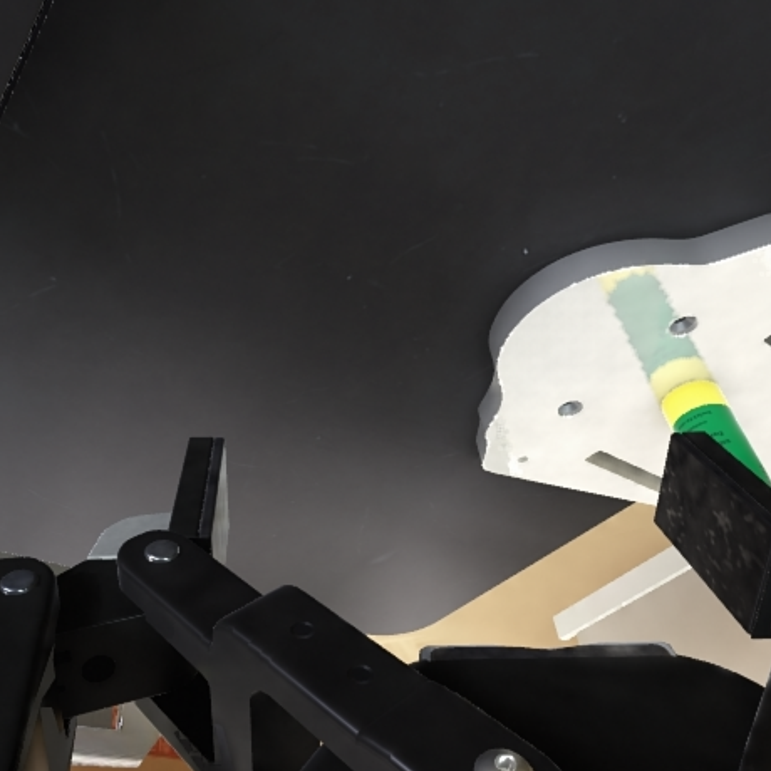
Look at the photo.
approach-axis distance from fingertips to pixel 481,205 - 18.6 cm
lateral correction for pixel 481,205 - Right
